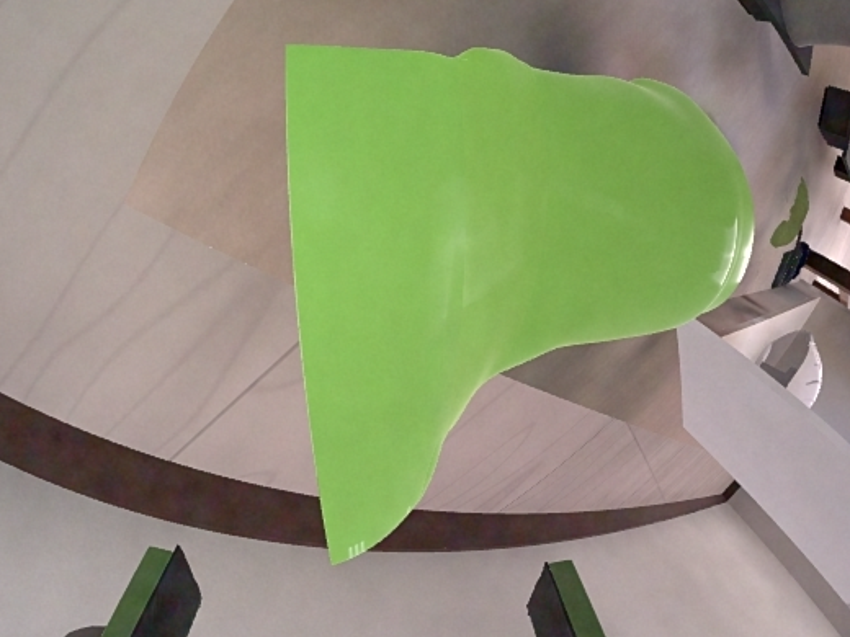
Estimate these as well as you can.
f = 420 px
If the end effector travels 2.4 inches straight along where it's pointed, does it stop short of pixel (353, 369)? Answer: yes
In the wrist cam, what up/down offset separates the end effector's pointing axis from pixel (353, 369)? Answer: 0.5 inches up
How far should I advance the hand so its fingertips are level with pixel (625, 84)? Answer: ~9.3 inches
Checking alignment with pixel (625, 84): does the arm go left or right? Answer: right
